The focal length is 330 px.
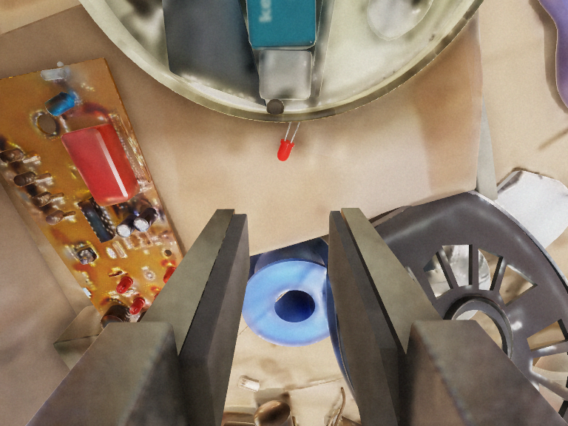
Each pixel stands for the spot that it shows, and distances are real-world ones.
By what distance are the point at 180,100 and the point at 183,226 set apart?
0.184 feet

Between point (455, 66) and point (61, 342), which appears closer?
point (455, 66)

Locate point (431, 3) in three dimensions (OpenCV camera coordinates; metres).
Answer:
(0.049, -0.069, 0.108)

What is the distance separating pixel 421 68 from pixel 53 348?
0.734 feet

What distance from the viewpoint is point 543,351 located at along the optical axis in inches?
5.80

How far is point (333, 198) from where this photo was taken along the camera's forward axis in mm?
148

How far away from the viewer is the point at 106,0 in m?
0.110

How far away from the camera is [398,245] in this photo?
152 mm

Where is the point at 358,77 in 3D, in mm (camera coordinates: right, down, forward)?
(27, -50, 120)

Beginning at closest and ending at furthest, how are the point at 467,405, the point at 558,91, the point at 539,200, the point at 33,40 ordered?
the point at 467,405
the point at 33,40
the point at 558,91
the point at 539,200

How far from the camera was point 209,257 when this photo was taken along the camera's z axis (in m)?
0.055

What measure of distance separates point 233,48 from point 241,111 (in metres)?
0.023

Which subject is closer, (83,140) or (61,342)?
(83,140)

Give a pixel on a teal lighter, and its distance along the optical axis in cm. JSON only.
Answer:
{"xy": [278, 57], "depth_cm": 10.7}

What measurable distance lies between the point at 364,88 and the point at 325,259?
96 millimetres

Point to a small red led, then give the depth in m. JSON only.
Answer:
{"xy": [286, 146], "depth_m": 0.127}

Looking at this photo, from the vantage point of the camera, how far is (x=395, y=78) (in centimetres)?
11.2

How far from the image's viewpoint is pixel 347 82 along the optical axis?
120 millimetres

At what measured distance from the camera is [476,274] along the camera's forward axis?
15.3cm
